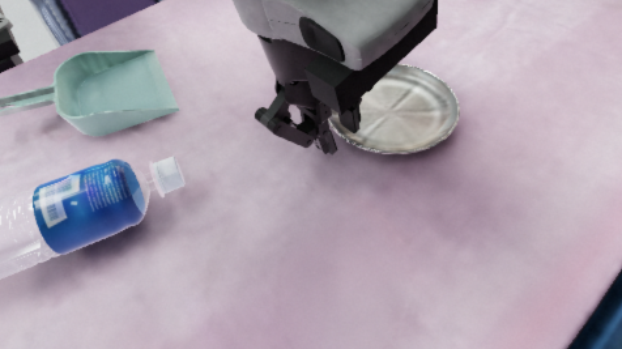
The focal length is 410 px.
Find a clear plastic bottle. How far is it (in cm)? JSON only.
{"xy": [124, 195], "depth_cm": 34.0}
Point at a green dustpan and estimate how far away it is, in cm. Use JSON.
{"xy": [85, 103], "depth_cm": 51.3}
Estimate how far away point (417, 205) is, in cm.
36.3
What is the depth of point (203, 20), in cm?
63.4
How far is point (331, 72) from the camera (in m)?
0.232
